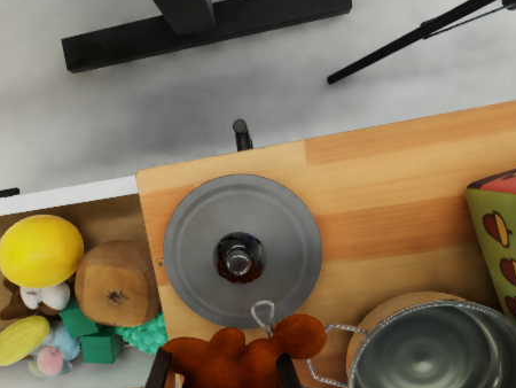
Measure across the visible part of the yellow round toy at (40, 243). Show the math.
Actual size ≈ 6.1 cm
Endpoints: (40, 214), (40, 287)
Apparent size = 287 - 214 = 73 px
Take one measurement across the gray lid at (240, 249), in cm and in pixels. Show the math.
Actual size ≈ 9.8 cm
Endpoints: (186, 195), (298, 307)
Apparent size = √((298 - 186)² + (307 - 195)²) = 158 px
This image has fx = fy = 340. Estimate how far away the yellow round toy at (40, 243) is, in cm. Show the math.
Depth = focal length · actual size / apparent size = 340 · 6.1 / 73 = 28.4 cm
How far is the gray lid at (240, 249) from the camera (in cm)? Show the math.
Depth = focal length · actual size / apparent size = 340 · 9.8 / 158 = 21.1 cm
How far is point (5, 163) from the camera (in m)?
0.84
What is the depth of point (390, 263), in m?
0.20
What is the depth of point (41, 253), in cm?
26.9
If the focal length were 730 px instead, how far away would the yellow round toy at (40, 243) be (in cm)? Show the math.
Depth = focal length · actual size / apparent size = 730 · 6.1 / 73 = 61.0 cm
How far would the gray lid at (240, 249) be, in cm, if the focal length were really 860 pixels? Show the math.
Depth = focal length · actual size / apparent size = 860 · 9.8 / 158 = 53.3 cm
